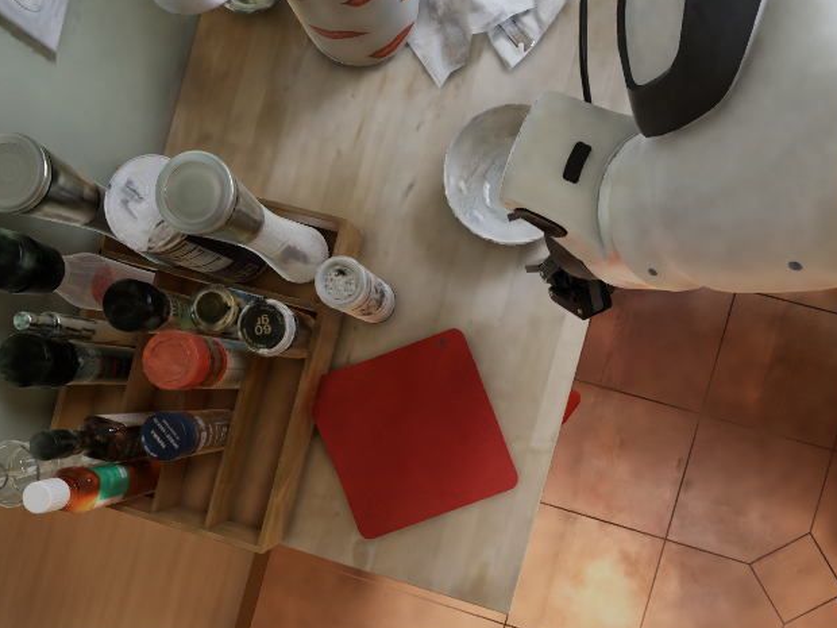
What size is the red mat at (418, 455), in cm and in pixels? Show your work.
True size ≈ 18.9 cm
Edge pixels: (382, 354), (440, 514)
Apparent size = √((440 − 382)² + (514 − 354)²) = 170 px
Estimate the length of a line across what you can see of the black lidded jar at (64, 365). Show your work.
True size ≈ 4.5 cm
Edge pixels: (63, 385), (66, 339)
Apparent size = √((66 − 63)² + (385 − 339)²) = 46 px
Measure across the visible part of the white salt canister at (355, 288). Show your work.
True size ≈ 4.7 cm
Edge pixels: (340, 310), (369, 271)
Apparent size = √((369 − 340)² + (310 − 271)²) = 49 px
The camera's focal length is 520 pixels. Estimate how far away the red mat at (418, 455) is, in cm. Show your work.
Depth = focal length × true size / apparent size = 520 × 18.9 / 170 = 57.8 cm
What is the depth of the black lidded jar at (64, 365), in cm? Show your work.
Depth = focal length × true size / apparent size = 520 × 4.5 / 46 = 50.9 cm
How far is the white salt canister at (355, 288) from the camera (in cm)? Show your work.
Depth = focal length × true size / apparent size = 520 × 4.7 / 49 = 49.9 cm
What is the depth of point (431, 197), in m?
0.586
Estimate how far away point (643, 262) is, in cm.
26.4
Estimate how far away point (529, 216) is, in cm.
29.1
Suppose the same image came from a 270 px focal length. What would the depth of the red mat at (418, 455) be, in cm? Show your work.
Depth = focal length × true size / apparent size = 270 × 18.9 / 170 = 30.0 cm
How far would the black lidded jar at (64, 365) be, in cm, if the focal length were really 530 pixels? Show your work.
Depth = focal length × true size / apparent size = 530 × 4.5 / 46 = 51.8 cm
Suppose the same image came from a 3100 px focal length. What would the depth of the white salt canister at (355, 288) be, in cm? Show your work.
Depth = focal length × true size / apparent size = 3100 × 4.7 / 49 = 297.3 cm
